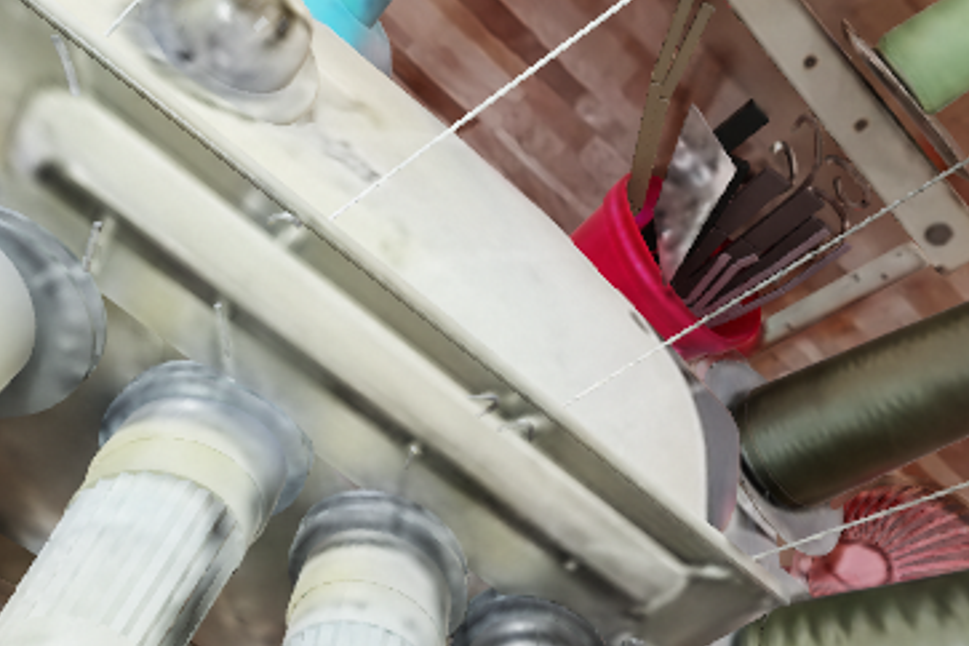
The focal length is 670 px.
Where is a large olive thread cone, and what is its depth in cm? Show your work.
Pixel: (911, 412)
Opposite edges: (903, 326), (956, 442)
Apparent size = sqrt((956 - 903)^2 + (442 - 326)^2) = 128 px
Real size ≈ 6.0 cm
Distance from the camera = focal length * real size / apparent size = 670 * 6.0 / 128 = 31.4 cm
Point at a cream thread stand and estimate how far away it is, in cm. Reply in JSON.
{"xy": [788, 41], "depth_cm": 34.3}
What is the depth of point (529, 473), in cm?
10.0
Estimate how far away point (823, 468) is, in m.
0.35
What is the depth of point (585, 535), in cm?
10.5
